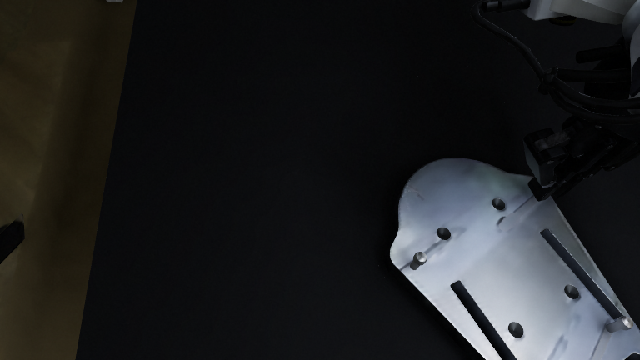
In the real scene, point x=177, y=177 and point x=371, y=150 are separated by 20.3 centimetres, point to point.
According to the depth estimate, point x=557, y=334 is 37.2 centimetres from the camera.
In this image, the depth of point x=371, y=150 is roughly 47.8 centimetres.
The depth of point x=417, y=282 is 38.4 centimetres.
